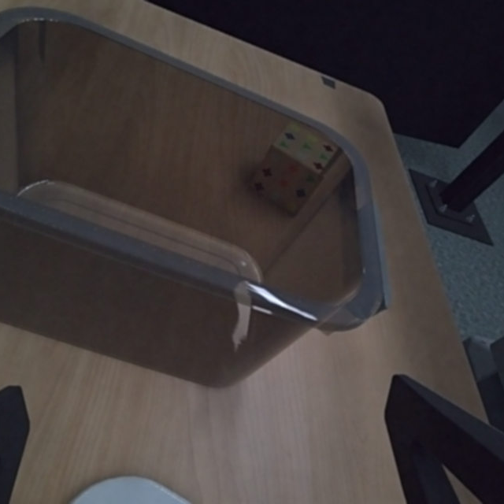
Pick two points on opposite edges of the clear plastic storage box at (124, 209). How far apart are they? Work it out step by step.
True size ~ 18.9 cm
Opposite edges: (67, 344), (188, 63)
Apparent size = sqrt((188 - 67)**2 + (344 - 63)**2) = 306 px
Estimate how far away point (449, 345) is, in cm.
41.0
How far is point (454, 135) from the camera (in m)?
1.729
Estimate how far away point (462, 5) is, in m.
1.339
